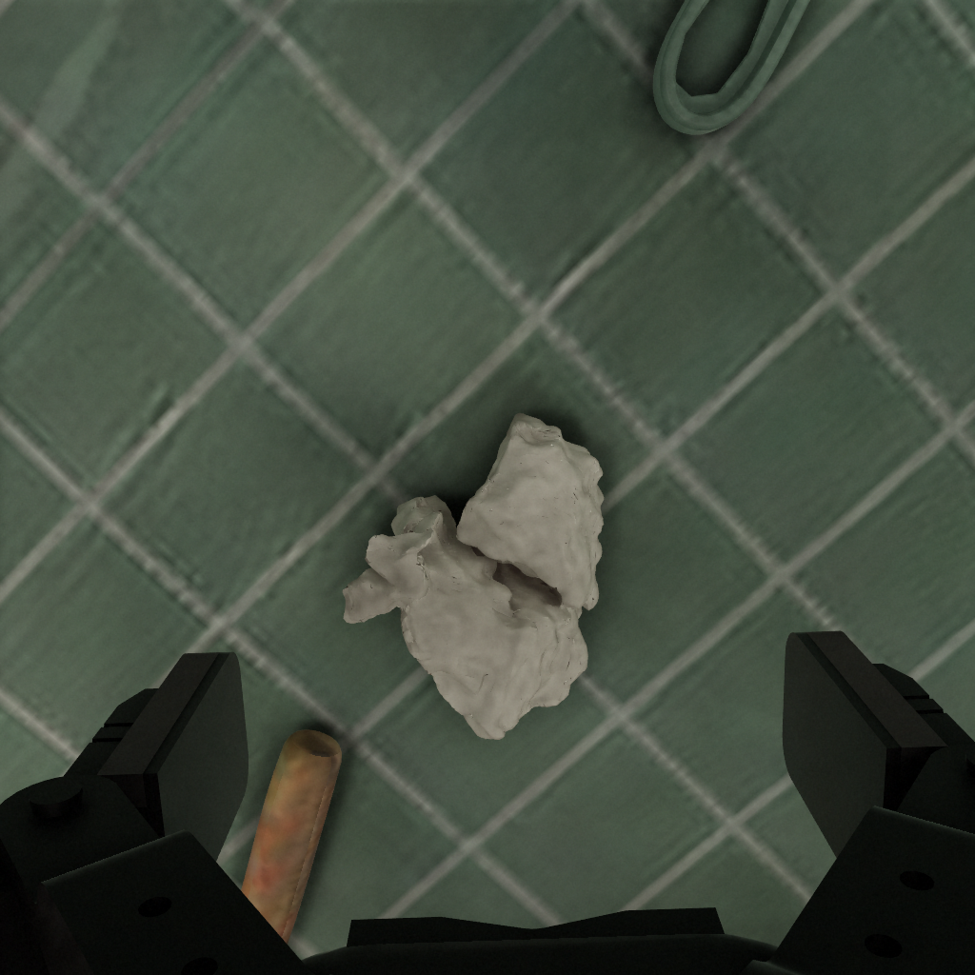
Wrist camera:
TCP centering move for the wooden stick at x=279, y=891:
Left: 49 millimeters, down: 75 millimeters
distance, fingertips to the crumpled tissue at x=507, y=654:
42 millimeters
EE vertical move in image to aim at the point at x=431, y=497:
Up
fingertips → the point at x=778, y=23:
133 millimeters
L/R of the point at x=431, y=497 w.r.t. gripper:
Left
the point at x=239, y=17 separation from fingertips:
137 millimeters
